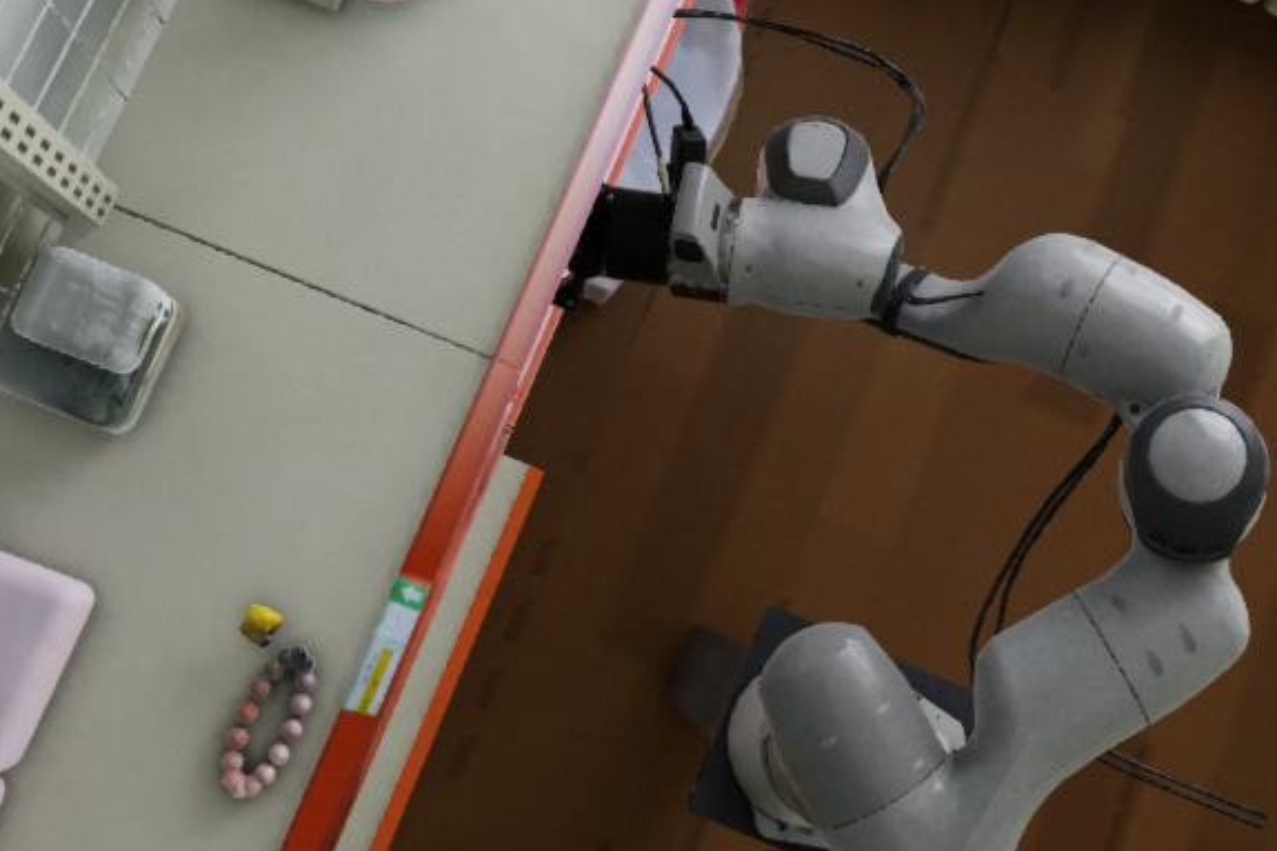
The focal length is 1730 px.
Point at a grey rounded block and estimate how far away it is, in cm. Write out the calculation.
Location: (112, 329)
Endpoints: (71, 355), (107, 264)
Size in the image = sqrt((107 - 71)**2 + (355 - 264)**2) = 98 px
Physical size ~ 6.0 cm
Distance = focal length * physical size / size in the image = 1730 * 6.0 / 98 = 105.9 cm
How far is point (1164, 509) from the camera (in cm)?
122.4
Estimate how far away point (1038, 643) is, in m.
1.255
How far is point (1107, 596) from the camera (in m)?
1.262
